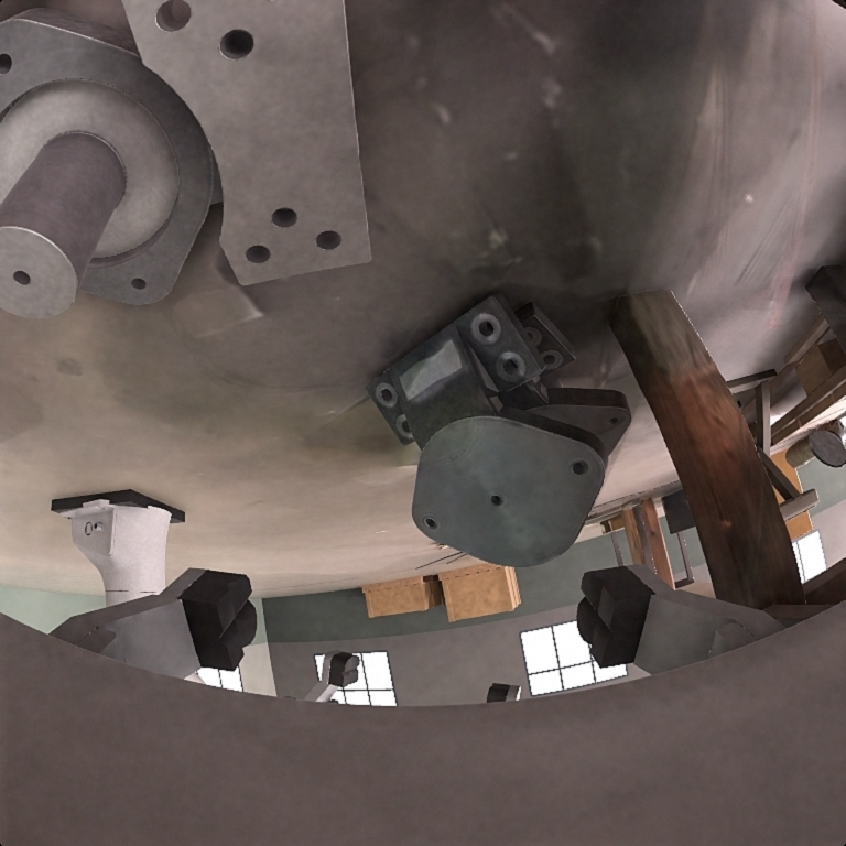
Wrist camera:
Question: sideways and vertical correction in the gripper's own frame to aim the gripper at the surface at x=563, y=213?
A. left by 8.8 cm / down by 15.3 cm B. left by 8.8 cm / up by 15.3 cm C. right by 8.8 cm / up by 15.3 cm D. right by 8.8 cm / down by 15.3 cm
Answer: C. right by 8.8 cm / up by 15.3 cm

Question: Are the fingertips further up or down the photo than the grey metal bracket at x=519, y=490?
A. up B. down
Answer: B. down

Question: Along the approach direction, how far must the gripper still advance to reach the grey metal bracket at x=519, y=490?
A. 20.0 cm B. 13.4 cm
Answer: A. 20.0 cm

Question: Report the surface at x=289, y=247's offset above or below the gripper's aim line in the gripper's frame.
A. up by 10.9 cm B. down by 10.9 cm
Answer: A. up by 10.9 cm

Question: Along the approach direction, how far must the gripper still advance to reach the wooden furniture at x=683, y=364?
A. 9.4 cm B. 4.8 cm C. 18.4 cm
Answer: C. 18.4 cm

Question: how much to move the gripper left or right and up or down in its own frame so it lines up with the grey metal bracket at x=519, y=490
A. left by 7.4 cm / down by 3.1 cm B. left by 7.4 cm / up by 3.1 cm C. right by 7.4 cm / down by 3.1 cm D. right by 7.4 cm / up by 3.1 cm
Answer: C. right by 7.4 cm / down by 3.1 cm

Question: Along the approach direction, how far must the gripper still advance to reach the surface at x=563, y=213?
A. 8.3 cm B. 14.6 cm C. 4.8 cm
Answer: B. 14.6 cm

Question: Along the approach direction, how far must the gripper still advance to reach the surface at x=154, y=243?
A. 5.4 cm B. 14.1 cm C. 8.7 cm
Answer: C. 8.7 cm

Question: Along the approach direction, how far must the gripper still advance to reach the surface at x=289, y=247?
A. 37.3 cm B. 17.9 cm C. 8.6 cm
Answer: C. 8.6 cm

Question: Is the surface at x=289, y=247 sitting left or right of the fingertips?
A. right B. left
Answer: B. left

